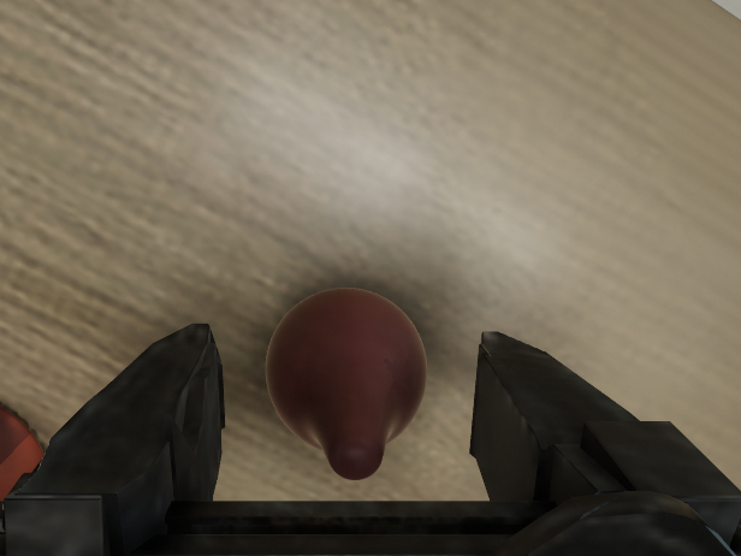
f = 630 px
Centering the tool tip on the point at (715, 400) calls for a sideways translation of eight centimetres to the right.
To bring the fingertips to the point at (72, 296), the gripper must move six centimetres to the left, one centimetre up and two centimetres forward.
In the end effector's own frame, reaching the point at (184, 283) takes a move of three centimetres to the left, one centimetre up and two centimetres forward.
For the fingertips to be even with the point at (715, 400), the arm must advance two centimetres.
